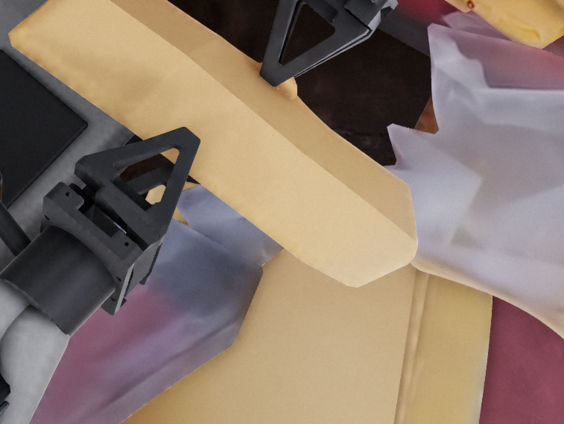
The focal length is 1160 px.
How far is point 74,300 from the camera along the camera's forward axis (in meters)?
0.69

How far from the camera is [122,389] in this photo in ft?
3.28

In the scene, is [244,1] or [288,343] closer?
[288,343]

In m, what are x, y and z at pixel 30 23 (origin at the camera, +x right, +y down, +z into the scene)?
(-0.169, -0.126, 0.789)

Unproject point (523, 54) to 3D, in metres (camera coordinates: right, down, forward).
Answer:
(0.222, -0.145, 1.069)

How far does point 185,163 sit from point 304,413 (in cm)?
40.3

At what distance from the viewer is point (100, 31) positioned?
790 millimetres

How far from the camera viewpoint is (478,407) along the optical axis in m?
1.08

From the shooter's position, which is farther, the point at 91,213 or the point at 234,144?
the point at 234,144

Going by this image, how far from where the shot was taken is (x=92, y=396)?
0.99 metres

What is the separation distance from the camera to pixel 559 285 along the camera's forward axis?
1114 millimetres

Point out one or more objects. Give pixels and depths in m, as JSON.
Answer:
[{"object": "tan packet", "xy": [373, 226], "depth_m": 0.772}]

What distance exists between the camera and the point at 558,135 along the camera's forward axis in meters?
1.07

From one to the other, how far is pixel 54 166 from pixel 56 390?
0.53m

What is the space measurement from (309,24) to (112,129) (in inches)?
16.38

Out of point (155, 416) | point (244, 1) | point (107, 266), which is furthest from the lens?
point (244, 1)

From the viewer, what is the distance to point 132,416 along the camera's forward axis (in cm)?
104.8

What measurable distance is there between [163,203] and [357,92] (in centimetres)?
108.5
